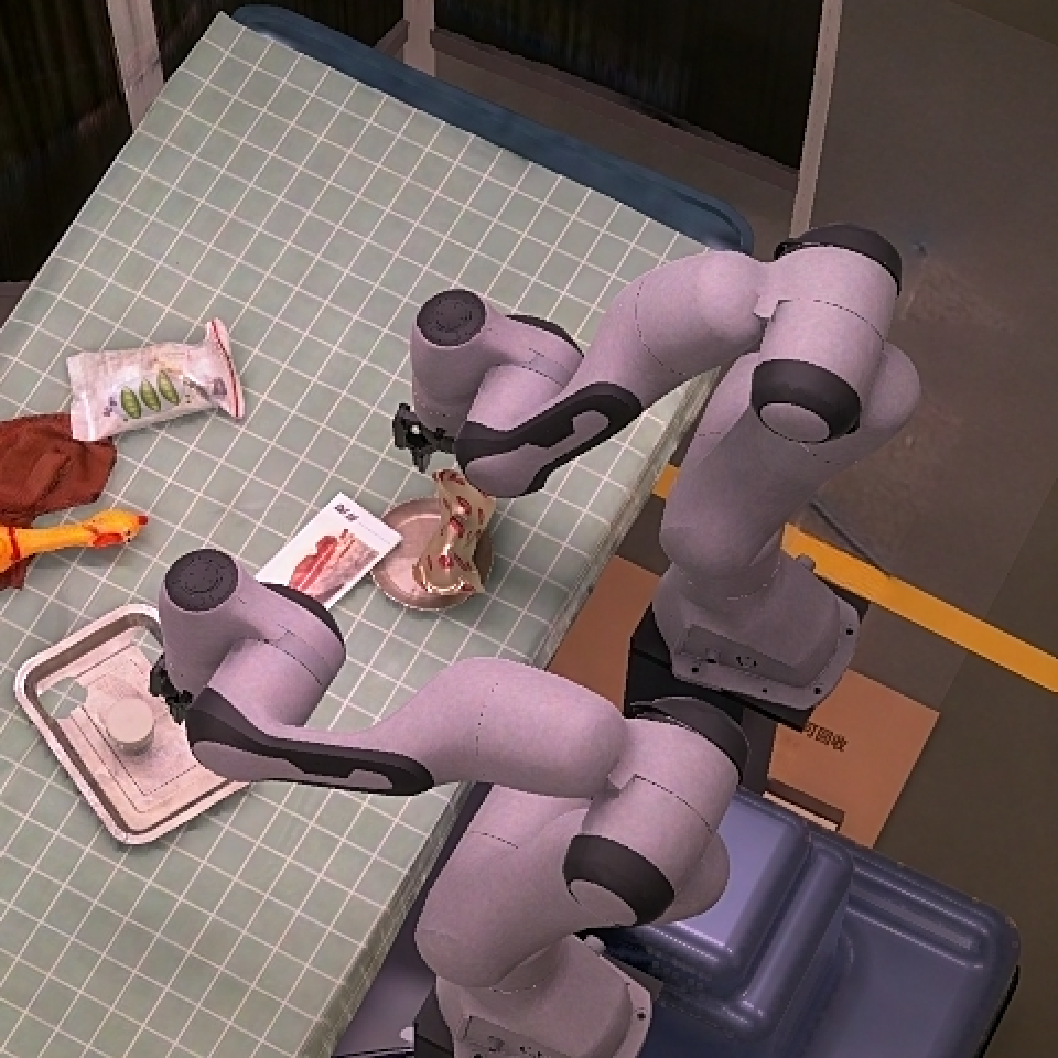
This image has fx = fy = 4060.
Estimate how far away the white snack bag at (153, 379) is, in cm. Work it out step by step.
Physical size ~ 18.4 cm
Edges: (72, 392), (235, 366)
Size in pixels = sqrt((235 - 72)**2 + (392 - 366)**2) = 165 px
Depth = focal length * physical size / size in pixels = 4060 * 18.4 / 165 = 452.8 cm
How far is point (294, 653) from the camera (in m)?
3.739
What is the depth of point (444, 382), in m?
4.094
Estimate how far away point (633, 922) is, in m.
3.584
